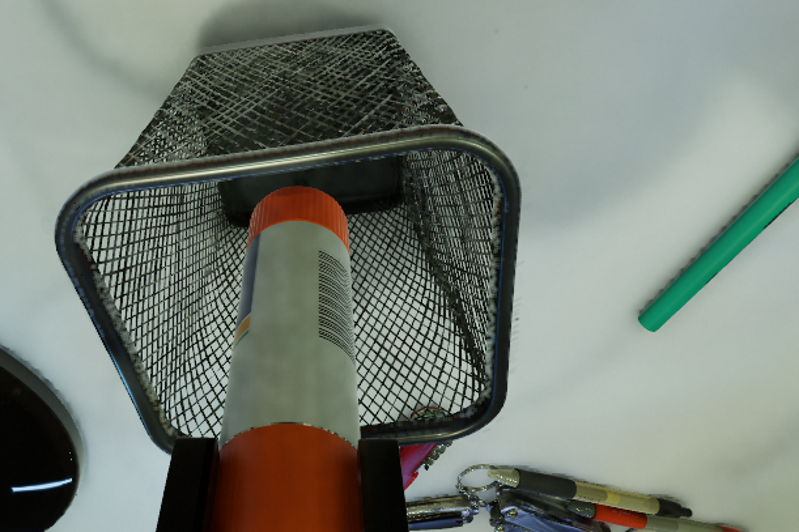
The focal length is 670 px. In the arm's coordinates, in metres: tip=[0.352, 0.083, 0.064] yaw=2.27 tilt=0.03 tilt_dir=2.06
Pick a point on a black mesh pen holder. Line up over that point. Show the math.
Black mesh pen holder: at (358, 150)
Going straight down, the gripper lands at: (287, 254)
Gap right in the picture: about 0.015 m
Gap up in the picture: about 0.040 m
Picture right, in the arm's axes = (cos(yaw), sin(yaw)) = (cos(2.27), sin(2.27)) = (-0.644, 0.765)
Picture up, in the arm's axes = (-sin(yaw), cos(yaw)) = (-0.765, -0.644)
Move = gap right * picture right + gap up * picture up = 0.015 * (-0.644, 0.765) + 0.040 * (-0.765, -0.644) = (-0.040, -0.014) m
Goal = tip + move = (0.352, 0.083) + (-0.040, -0.014) = (0.312, 0.069) m
Length of the move = sqrt((-0.040)^2 + (-0.014)^2) = 0.042 m
Lined up already (within 0.02 m)? 0.042 >= 0.02, so no
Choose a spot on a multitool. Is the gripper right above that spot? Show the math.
Multitool: at (525, 526)
Going straight down, the gripper lands at: (287, 254)
Gap right in the picture: about 0.136 m
Gap up in the picture: about -0.263 m
Picture right, in the arm's axes = (cos(yaw), sin(yaw)) = (cos(2.27), sin(2.27)) = (-0.644, 0.765)
Picture up, in the arm's axes = (-sin(yaw), cos(yaw)) = (-0.765, -0.644)
Move = gap right * picture right + gap up * picture up = 0.136 * (-0.644, 0.765) + (-0.263) * (-0.765, -0.644) = (0.114, 0.273) m
Goal = tip + move = (0.352, 0.083) + (0.114, 0.273) = (0.466, 0.356) m
Length of the move = sqrt(0.114^2 + 0.273^2) = 0.296 m
Lined up (within 0.02 m)? 0.296 >= 0.02, so no
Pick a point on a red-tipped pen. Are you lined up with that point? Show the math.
Red-tipped pen: at (593, 511)
Going straight down, the gripper lands at: (287, 254)
Gap right in the picture: about 0.180 m
Gap up in the picture: about -0.263 m
Picture right, in the arm's axes = (cos(yaw), sin(yaw)) = (cos(2.27), sin(2.27)) = (-0.644, 0.765)
Picture up, in the arm's axes = (-sin(yaw), cos(yaw)) = (-0.765, -0.644)
Move = gap right * picture right + gap up * picture up = 0.180 * (-0.644, 0.765) + (-0.263) * (-0.765, -0.644) = (0.085, 0.307) m
Goal = tip + move = (0.352, 0.083) + (0.085, 0.307) = (0.437, 0.390) m
Length of the move = sqrt(0.085^2 + 0.307^2) = 0.319 m
Lined up (within 0.02 m)? 0.319 >= 0.02, so no
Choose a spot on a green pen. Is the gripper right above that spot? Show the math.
Green pen: at (780, 200)
Going straight down, the gripper lands at: (287, 254)
Gap right in the picture: about 0.191 m
Gap up in the picture: about -0.040 m, after correcting for the viewing angle (in raw pixels, the point is above the landing spot)
Picture right, in the arm's axes = (cos(yaw), sin(yaw)) = (cos(2.27), sin(2.27)) = (-0.644, 0.765)
Picture up, in the arm's axes = (-sin(yaw), cos(yaw)) = (-0.765, -0.644)
Move = gap right * picture right + gap up * picture up = 0.191 * (-0.644, 0.765) + (-0.040) * (-0.765, -0.644) = (-0.092, 0.172) m
Goal = tip + move = (0.352, 0.083) + (-0.092, 0.172) = (0.260, 0.255) m
Length of the move = sqrt((-0.092)^2 + 0.172^2) = 0.195 m
Lined up (within 0.02 m)? 0.195 >= 0.02, so no
